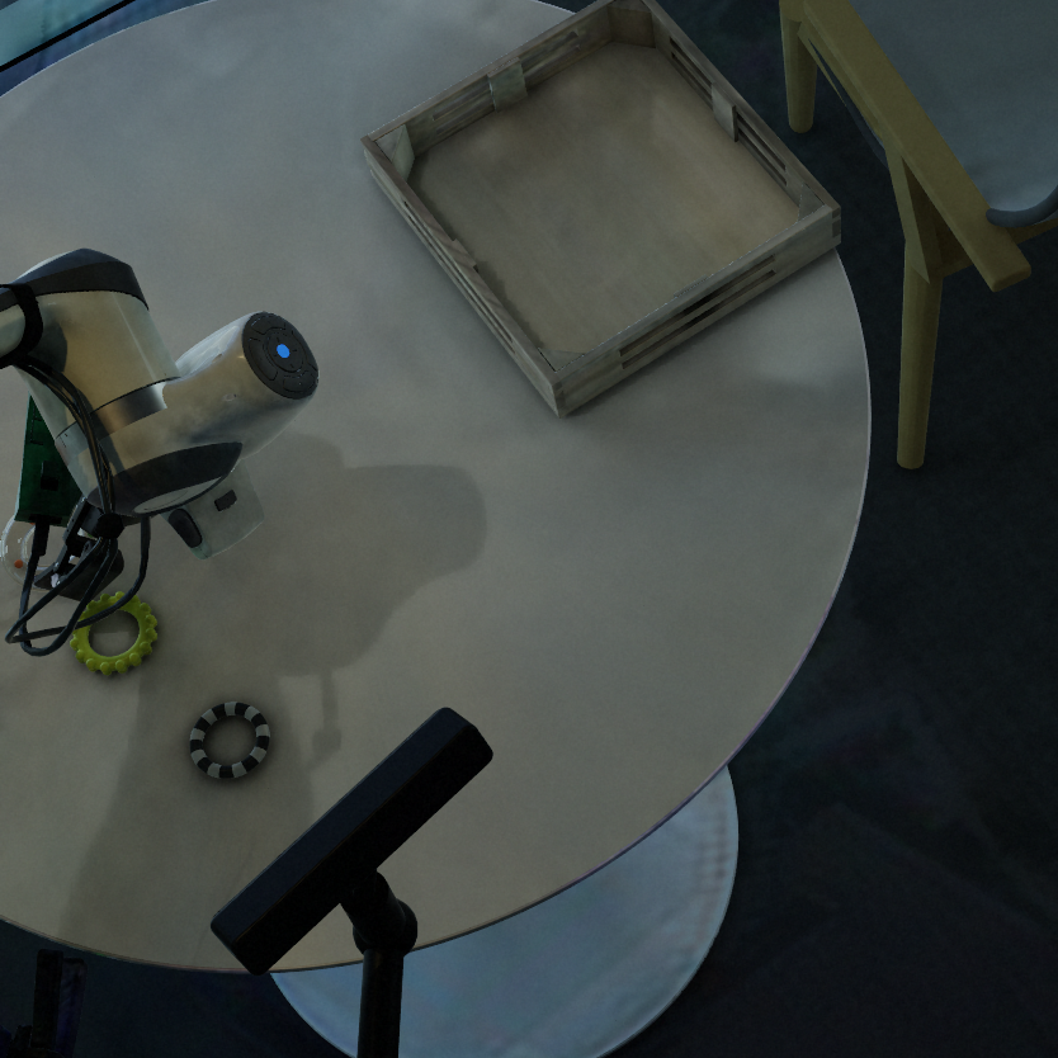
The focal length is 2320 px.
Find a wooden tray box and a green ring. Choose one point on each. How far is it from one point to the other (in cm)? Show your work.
Wooden tray box: pixel (607, 208), depth ≈ 195.9 cm
Green ring: pixel (145, 634), depth ≈ 179.6 cm
Difference across the image ≈ 49.6 cm
Depth difference = 195.9 - 179.6 = 16.3 cm
Straight-line distance = sqrt(difference across the image^2 + depth difference^2) = sqrt(49.6^2 + 16.3^2) = 52.2 cm
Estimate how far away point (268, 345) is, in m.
1.590
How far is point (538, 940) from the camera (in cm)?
274.2
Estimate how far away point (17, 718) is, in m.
1.783
